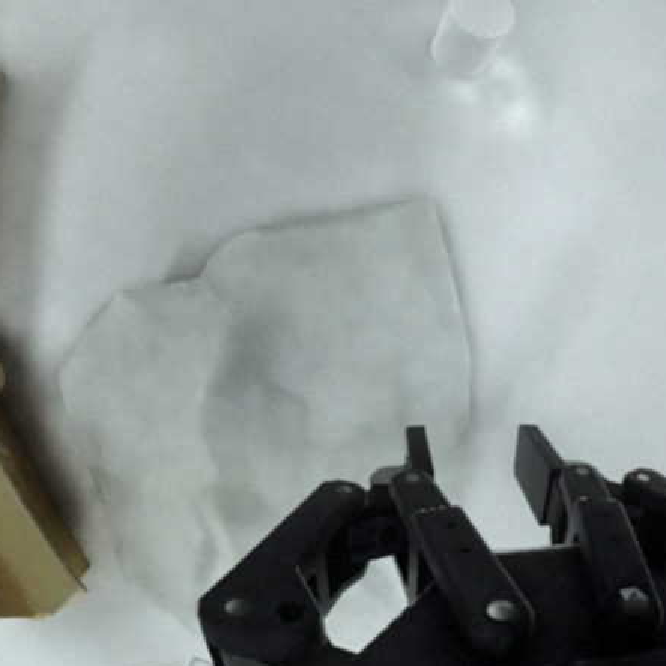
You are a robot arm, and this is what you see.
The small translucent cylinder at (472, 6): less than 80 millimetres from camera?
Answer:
No
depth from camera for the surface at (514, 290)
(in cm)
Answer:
About 17.6 centimetres
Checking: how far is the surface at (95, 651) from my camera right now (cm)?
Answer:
About 24.4 centimetres
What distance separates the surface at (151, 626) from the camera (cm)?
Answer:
About 23.1 centimetres
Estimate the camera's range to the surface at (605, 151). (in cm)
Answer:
About 16.0 centimetres
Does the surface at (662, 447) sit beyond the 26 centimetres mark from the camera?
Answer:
No
